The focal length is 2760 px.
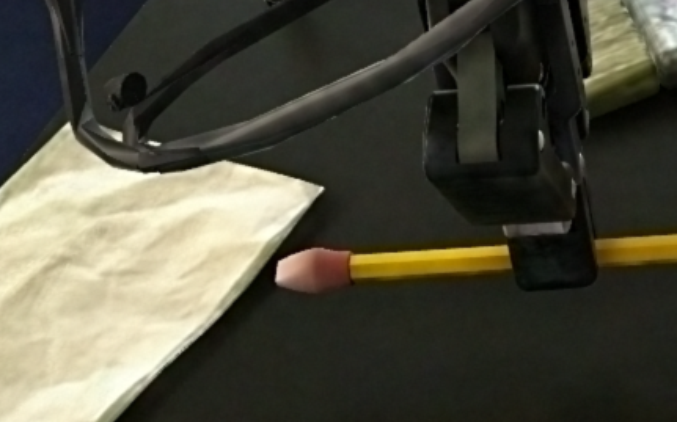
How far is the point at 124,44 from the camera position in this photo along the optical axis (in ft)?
3.016

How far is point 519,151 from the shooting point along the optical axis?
0.642 metres

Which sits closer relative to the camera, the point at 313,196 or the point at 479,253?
the point at 479,253

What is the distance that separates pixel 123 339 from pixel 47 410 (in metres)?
0.032

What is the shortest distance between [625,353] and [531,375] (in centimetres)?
2.6

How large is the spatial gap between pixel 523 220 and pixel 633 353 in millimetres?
81

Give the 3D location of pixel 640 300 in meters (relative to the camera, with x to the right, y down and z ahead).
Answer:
(0.084, 0.025, 0.769)

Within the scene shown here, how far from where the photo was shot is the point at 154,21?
926mm

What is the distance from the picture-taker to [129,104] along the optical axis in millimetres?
539

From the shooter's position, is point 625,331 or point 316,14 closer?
point 625,331

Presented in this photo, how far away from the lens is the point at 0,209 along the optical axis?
86.0cm

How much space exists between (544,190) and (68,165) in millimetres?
250

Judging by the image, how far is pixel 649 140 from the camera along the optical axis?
2.698 ft

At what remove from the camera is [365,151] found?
2.779ft

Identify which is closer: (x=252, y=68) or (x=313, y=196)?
(x=313, y=196)

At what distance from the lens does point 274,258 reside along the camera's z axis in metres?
0.817

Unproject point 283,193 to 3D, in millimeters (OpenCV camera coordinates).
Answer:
(-17, -5, 832)
